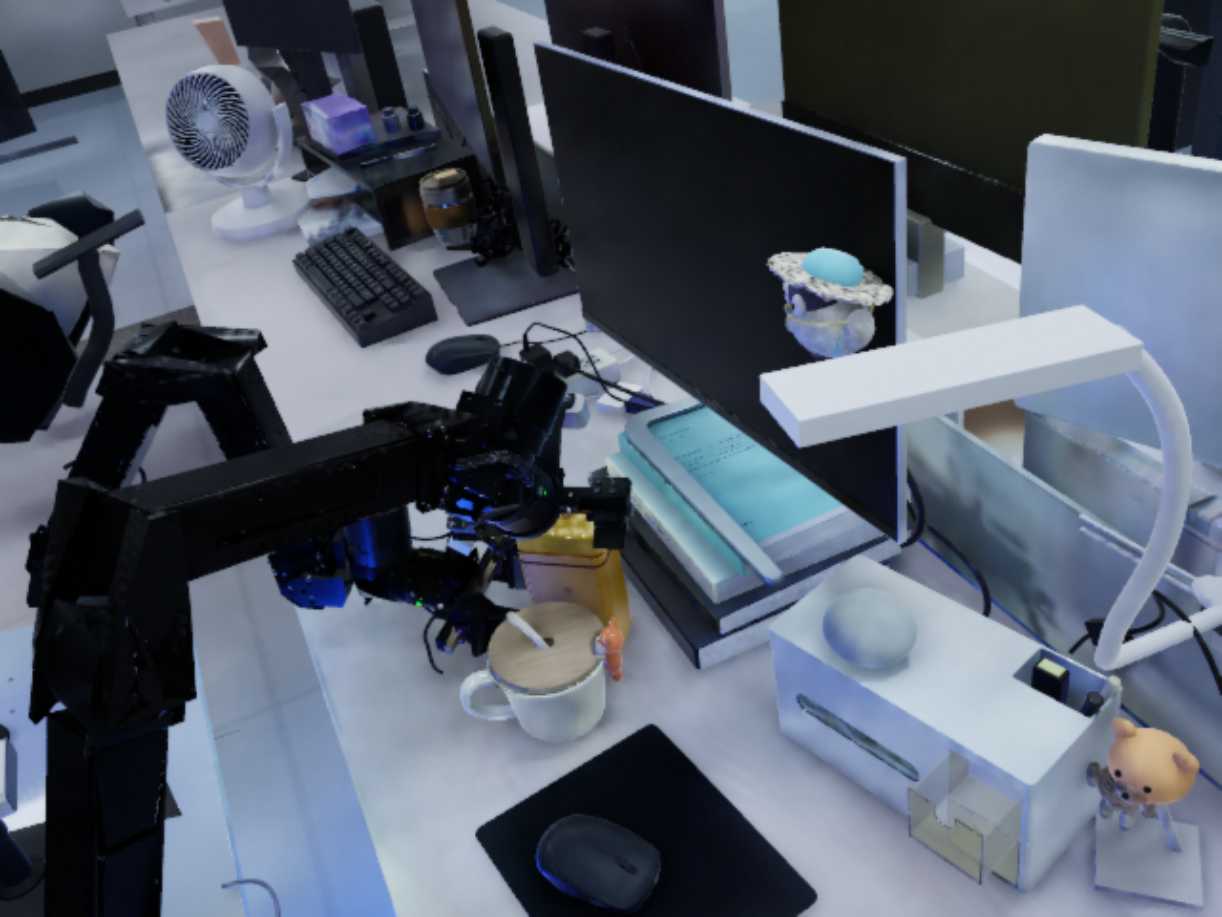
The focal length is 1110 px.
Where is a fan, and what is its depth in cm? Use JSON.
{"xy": [220, 104], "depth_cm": 199.5}
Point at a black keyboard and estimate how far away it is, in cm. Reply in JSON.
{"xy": [375, 277], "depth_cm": 175.6}
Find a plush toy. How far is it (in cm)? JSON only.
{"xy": [837, 291], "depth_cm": 68.6}
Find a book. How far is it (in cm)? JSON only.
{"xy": [699, 566], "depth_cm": 101.6}
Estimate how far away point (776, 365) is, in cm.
89.8
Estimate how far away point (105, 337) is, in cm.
251.9
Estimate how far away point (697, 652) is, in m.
0.994
